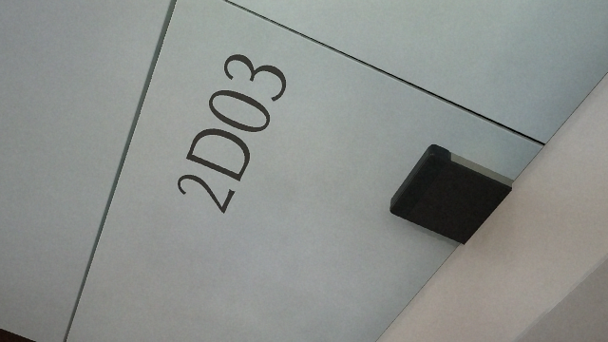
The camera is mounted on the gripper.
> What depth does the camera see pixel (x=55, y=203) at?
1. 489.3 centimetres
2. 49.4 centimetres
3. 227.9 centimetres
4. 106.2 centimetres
2.
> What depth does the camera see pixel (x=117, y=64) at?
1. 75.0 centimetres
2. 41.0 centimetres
2.
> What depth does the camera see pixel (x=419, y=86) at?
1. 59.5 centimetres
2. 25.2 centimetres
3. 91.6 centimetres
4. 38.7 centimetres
4.
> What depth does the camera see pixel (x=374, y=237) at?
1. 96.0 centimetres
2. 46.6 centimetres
2.
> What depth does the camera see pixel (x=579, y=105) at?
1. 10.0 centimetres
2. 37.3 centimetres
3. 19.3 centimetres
2.
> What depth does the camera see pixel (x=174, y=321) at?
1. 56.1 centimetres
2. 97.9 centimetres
1.
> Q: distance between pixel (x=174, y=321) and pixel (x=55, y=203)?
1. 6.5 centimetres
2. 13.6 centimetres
2.
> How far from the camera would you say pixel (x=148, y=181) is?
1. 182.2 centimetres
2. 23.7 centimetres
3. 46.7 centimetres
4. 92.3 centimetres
3.
